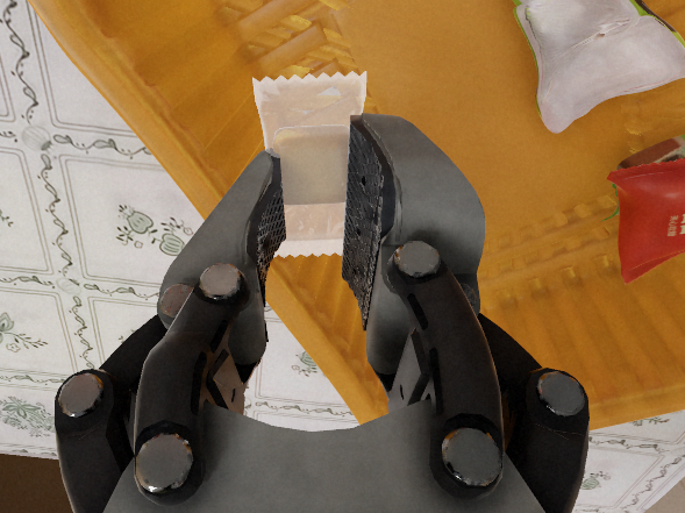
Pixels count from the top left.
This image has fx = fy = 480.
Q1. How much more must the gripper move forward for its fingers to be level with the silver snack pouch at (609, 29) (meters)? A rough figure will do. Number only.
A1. 0.05

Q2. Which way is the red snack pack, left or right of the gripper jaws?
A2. right

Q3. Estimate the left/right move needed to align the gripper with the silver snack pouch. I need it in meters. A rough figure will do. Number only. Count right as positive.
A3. +0.10

